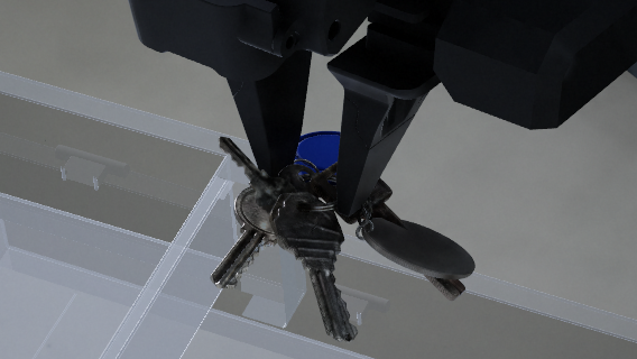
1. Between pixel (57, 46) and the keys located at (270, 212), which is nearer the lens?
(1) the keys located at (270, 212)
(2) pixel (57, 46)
1
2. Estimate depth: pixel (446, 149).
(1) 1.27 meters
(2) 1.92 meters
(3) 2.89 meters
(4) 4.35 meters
1
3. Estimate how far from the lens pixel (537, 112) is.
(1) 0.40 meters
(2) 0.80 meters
2
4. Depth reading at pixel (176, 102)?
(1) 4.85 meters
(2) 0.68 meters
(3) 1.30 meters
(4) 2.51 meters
3
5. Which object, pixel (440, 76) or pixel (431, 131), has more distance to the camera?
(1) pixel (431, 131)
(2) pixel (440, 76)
1
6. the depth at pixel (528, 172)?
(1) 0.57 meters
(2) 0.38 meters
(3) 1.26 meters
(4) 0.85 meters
3
